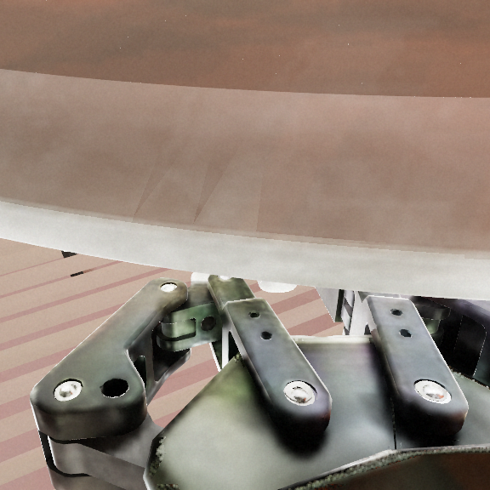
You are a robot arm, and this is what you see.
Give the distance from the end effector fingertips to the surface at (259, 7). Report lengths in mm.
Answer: 102 mm
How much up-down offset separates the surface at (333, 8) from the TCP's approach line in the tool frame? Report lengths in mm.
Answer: 99 mm up
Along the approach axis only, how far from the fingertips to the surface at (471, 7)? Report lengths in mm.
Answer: 12 mm
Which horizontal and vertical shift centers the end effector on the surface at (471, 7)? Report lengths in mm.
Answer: 70 mm to the right, then 98 mm up
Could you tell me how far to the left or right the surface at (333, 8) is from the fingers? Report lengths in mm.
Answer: 18 mm to the right
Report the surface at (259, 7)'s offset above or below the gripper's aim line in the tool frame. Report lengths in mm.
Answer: 99 mm up
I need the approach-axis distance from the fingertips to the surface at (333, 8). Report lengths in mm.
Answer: 15 mm
